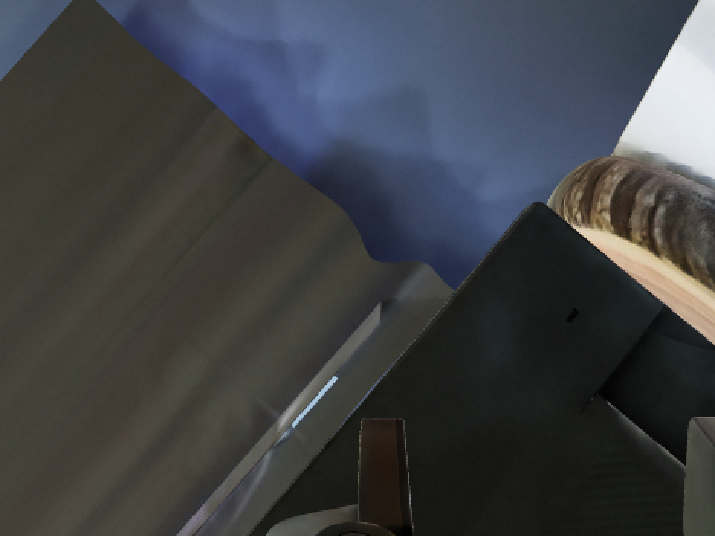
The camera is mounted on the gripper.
Input: camera to the spot at (532, 37) longer than camera to the spot at (631, 125)? Reply YES or NO.
Output: YES
Input: Which lies at the greater depth: the spot at (375, 125) or the spot at (624, 336)?
Output: the spot at (375, 125)
Input: please estimate depth for the spot at (642, 23)
(in meters)
Output: 1.56 m
Input: Give me the range from the camera to the spot at (211, 419). (in meters)
Output: 1.50 m
Input: Camera distance of the spot at (16, 232) (meters)?
Output: 1.65 m
Input: Next, the distance between the spot at (211, 419) and the spot at (624, 336). (in meters)
Output: 1.11 m
